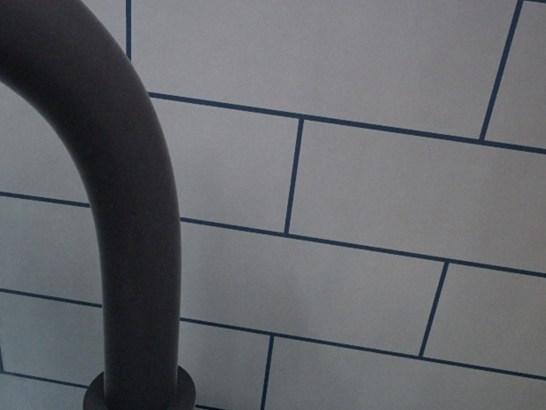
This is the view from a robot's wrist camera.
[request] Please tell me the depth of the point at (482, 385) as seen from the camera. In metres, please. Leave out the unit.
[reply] 0.166
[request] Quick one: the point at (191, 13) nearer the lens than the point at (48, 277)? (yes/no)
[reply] Yes.
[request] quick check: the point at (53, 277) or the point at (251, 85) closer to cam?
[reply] point at (251, 85)
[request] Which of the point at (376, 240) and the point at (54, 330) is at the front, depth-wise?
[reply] point at (376, 240)
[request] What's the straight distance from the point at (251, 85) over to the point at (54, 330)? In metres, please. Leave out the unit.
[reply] 0.113
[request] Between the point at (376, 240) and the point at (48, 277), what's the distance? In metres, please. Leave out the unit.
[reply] 0.109
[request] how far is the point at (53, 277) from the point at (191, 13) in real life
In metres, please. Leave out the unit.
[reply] 0.099
